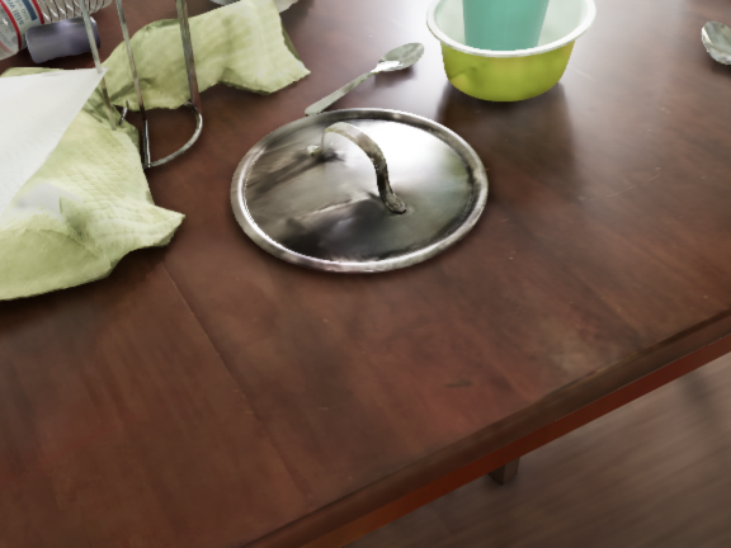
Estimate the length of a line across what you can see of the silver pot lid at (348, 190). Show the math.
Physical size ≈ 19.2 cm
Endpoints: (230, 190), (487, 190)
Apparent size = 487 - 230 = 257 px
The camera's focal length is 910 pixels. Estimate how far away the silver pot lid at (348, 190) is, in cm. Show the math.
Depth = focal length * physical size / apparent size = 910 * 19.2 / 257 = 68.0 cm
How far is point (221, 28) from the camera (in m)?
0.807
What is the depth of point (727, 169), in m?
0.671
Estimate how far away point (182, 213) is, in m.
0.703
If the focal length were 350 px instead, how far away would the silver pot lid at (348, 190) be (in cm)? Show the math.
Depth = focal length * physical size / apparent size = 350 * 19.2 / 257 = 26.1 cm
